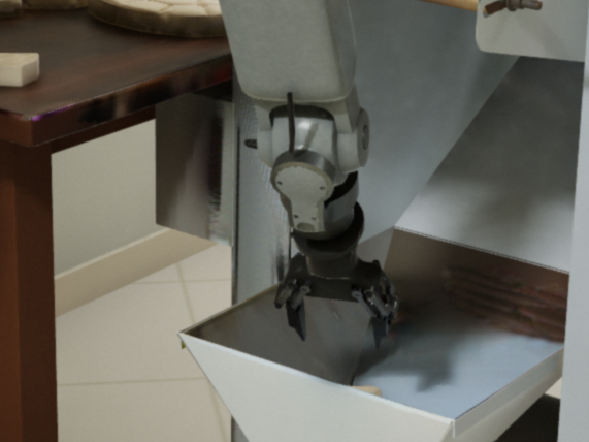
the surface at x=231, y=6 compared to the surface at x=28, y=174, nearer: The surface at x=231, y=6.
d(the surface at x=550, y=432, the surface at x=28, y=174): 0.69 meters.
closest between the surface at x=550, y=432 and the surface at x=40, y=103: The surface at x=40, y=103.
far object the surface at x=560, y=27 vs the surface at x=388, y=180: The surface at x=388, y=180.
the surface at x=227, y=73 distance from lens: 2.17 meters.
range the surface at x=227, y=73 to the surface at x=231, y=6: 0.53 meters.
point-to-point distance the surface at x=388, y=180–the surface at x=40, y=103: 0.48 meters.
